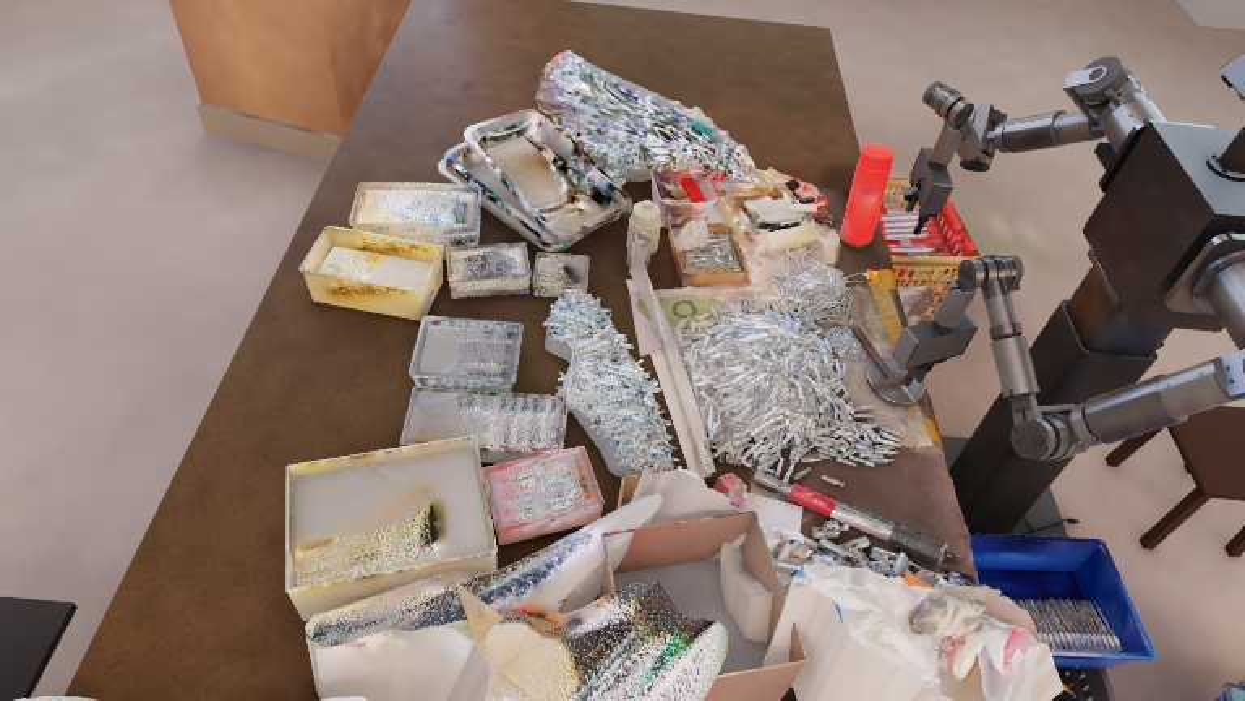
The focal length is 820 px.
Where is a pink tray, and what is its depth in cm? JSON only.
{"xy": [537, 484], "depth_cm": 149.4}
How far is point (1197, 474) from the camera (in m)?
2.060
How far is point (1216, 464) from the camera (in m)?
2.083
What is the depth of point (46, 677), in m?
1.776
